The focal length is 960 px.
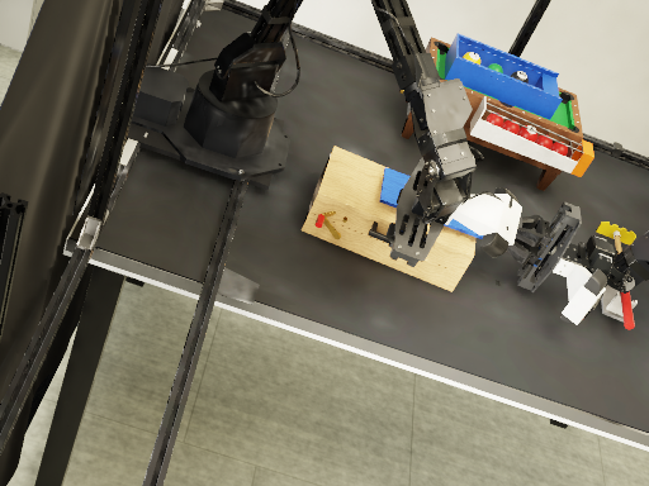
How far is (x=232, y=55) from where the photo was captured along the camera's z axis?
1.352 meters

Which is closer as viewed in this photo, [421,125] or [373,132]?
[421,125]

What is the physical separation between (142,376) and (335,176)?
2.834 feet

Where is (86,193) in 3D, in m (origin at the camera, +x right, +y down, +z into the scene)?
(-0.355, -0.075, 1.430)

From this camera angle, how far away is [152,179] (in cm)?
137.3

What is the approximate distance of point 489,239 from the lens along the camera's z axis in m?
1.190

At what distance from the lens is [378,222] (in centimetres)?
136.7

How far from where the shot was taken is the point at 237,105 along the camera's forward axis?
1.410 metres

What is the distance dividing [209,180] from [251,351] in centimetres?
87.4

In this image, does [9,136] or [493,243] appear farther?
[493,243]

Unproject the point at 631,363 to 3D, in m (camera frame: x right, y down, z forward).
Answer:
(0.464, 0.183, 1.445)

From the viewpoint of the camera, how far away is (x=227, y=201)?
1394mm

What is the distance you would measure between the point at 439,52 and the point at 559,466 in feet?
3.675

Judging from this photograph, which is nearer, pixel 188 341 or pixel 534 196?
pixel 188 341

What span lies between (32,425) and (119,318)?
1.164 ft

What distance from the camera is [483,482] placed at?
7.122ft

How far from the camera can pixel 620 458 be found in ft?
7.820

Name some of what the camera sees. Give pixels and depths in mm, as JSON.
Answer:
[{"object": "pool table", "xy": [539, 156], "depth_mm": 1625}]
